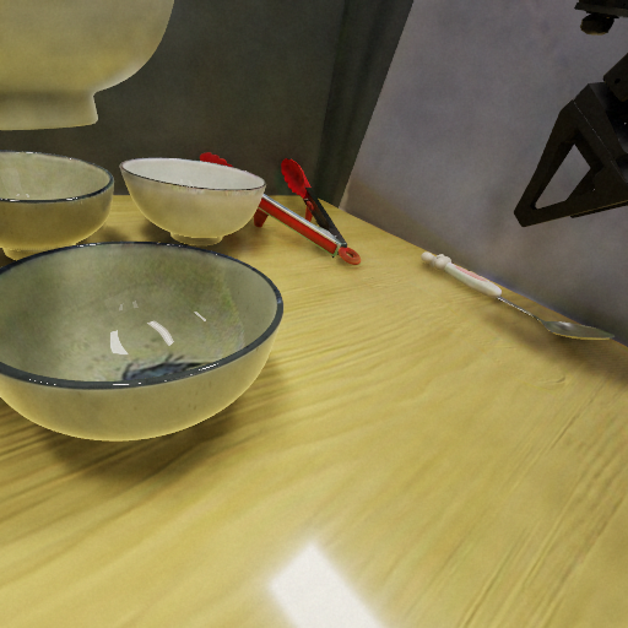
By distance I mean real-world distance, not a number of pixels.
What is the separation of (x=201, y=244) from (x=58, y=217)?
0.416ft

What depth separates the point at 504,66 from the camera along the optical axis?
1.125 ft

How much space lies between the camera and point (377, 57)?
1.519ft

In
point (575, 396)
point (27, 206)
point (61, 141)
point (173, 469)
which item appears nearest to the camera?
point (173, 469)

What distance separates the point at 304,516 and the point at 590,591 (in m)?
0.113

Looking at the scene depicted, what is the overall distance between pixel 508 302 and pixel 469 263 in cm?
8.9

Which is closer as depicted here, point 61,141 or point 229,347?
point 229,347

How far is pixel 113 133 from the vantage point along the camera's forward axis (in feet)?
1.296

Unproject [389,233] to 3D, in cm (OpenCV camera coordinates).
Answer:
(10.8, -11.5, 49.8)

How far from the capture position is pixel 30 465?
0.138 meters

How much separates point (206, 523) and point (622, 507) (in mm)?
195

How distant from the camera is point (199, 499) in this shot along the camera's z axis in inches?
5.43

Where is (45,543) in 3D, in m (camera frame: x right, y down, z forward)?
(-0.090, 0.077, 0.117)

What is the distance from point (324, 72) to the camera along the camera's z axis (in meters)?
0.484

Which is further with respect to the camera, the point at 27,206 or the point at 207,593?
the point at 27,206

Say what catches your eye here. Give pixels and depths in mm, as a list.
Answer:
- fish pattern bowl (98,335): 177 mm
- white bowl (199,199): 287 mm
- spoon (458,271): 379 mm

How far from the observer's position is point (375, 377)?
222mm

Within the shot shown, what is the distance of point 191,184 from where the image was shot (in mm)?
386
